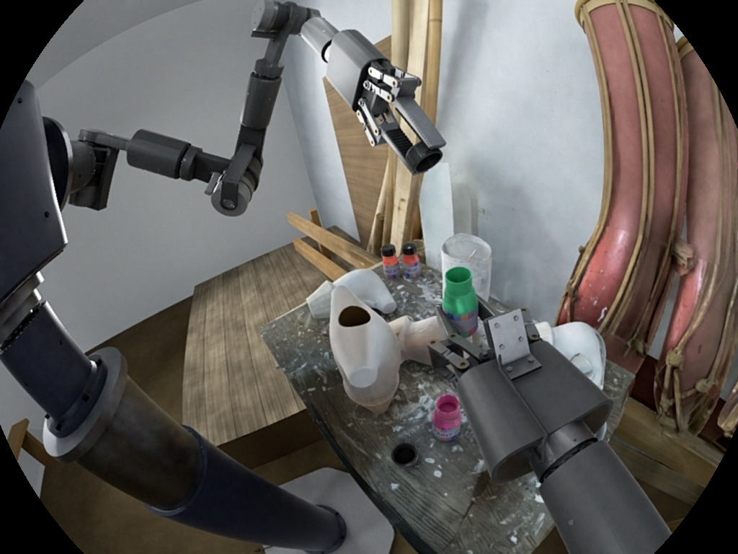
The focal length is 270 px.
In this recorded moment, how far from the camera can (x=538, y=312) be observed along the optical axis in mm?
809

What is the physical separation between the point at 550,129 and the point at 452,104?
0.310 metres

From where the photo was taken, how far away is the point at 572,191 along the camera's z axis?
0.547 metres

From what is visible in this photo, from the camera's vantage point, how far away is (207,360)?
3.998 feet

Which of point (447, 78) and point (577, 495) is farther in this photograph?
point (447, 78)

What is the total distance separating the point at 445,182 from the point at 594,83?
50.0 cm

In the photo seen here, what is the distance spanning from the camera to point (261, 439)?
0.893 meters

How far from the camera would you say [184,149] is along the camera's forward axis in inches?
16.15

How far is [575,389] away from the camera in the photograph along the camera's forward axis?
0.127 metres

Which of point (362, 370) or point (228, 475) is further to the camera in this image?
point (228, 475)

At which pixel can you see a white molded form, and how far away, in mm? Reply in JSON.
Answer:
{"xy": [362, 337], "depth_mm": 286}

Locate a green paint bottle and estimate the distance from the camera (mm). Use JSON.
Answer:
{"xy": [461, 304], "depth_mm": 269}

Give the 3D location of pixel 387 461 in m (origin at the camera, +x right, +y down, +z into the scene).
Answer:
(0.026, 0.257, 0.322)

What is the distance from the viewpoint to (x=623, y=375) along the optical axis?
1.002 ft

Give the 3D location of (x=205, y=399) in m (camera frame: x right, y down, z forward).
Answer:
(-0.744, 0.554, 1.003)

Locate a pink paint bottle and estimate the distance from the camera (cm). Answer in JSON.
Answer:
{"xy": [450, 418], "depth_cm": 29.8}

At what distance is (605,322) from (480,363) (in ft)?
1.284

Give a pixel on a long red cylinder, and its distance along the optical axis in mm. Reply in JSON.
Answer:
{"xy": [628, 229], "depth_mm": 332}

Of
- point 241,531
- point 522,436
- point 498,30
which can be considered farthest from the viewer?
point 498,30

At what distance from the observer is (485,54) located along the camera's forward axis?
51.3 cm

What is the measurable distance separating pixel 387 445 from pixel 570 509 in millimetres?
312
